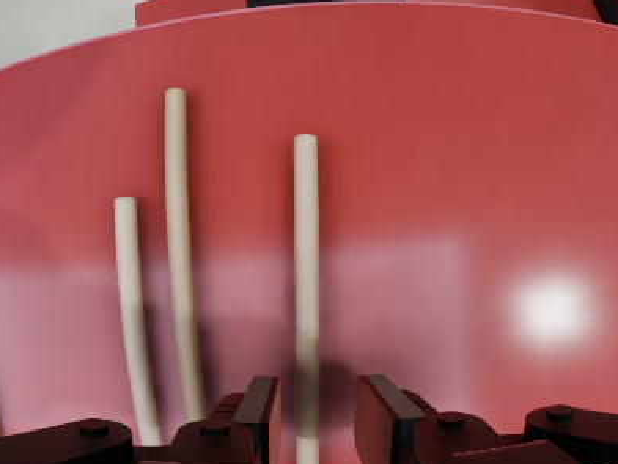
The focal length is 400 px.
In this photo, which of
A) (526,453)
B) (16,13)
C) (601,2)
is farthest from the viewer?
(16,13)

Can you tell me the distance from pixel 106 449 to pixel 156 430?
0.064 metres

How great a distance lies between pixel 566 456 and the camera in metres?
0.031

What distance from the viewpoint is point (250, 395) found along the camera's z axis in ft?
0.259

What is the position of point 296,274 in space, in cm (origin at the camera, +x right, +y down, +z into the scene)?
(-0.3, 1.1, 10.6)

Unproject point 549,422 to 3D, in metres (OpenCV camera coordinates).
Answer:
(0.039, 0.031, 0.051)

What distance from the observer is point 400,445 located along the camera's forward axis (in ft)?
0.206

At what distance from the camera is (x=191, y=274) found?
10.6cm

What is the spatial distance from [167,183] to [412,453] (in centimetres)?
9.1

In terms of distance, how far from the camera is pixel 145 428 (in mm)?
98

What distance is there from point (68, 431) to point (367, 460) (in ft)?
0.212

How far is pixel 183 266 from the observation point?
10.4cm

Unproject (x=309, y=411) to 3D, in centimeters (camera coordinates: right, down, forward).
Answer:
(0.0, 4.9, 10.1)

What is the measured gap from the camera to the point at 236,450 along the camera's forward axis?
0.161ft

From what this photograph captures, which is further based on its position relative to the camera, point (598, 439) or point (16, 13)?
point (16, 13)

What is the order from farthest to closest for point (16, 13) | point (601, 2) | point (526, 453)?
1. point (16, 13)
2. point (601, 2)
3. point (526, 453)

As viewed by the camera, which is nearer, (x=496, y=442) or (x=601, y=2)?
(x=496, y=442)

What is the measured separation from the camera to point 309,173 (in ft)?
0.354

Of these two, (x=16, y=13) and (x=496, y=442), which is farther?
(x=16, y=13)

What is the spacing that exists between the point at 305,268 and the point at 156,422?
6.4cm

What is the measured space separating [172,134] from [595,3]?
0.776m

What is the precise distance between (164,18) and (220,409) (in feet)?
1.758

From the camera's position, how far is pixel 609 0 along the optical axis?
1.505 ft
